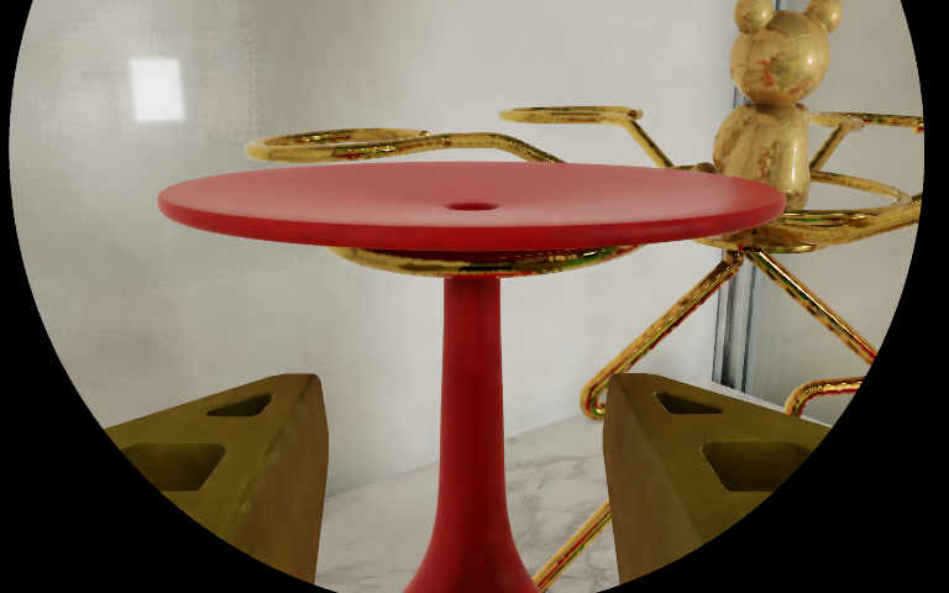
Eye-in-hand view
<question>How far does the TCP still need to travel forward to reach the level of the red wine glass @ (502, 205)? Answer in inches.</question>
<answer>Something like 0.6 inches.</answer>
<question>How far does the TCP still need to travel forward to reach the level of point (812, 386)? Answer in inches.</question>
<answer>Something like 3.4 inches.</answer>
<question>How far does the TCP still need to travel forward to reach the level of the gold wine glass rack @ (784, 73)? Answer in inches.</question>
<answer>Something like 3.9 inches.</answer>
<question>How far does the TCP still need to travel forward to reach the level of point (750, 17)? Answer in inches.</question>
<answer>Something like 4.2 inches.</answer>
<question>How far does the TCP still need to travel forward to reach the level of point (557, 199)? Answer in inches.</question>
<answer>Something like 0.7 inches.</answer>
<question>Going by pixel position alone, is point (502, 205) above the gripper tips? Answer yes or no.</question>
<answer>Yes.</answer>
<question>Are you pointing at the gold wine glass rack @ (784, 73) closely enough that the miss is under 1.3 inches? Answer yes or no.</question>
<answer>no</answer>
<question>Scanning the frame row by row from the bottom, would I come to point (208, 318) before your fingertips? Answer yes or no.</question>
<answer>No.</answer>
